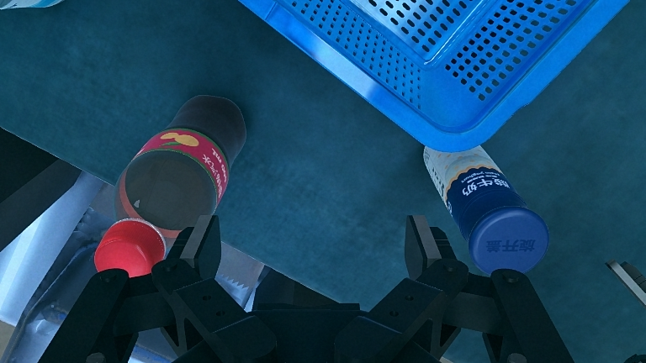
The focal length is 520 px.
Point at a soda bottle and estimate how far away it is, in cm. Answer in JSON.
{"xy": [212, 131], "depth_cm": 38.2}
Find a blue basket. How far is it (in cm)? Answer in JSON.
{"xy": [441, 104], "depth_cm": 40.7}
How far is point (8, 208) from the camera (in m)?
0.59
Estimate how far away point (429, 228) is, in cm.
20.4
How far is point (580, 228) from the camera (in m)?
0.52
